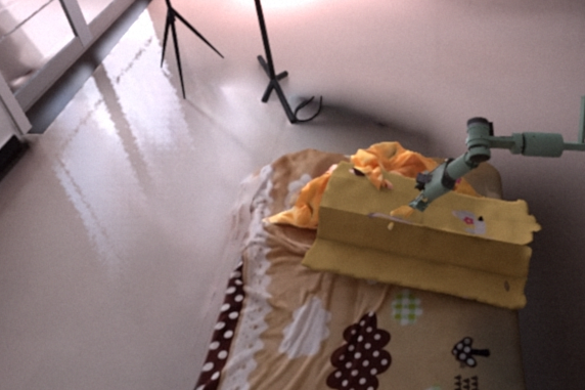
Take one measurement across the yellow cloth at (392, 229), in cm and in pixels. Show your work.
Real size ≈ 69.6 cm
Edge pixels: (318, 212), (529, 260)
Apparent size = √((529 - 318)² + (260 - 212)²) = 216 px
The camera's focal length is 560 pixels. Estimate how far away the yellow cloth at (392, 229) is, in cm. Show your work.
Depth = focal length × real size / apparent size = 560 × 69.6 / 216 = 180.4 cm
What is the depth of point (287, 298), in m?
1.799
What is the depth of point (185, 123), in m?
3.107
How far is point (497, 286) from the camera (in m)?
1.779
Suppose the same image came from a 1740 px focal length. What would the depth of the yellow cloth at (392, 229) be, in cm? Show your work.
Depth = focal length × real size / apparent size = 1740 × 69.6 / 216 = 560.7 cm
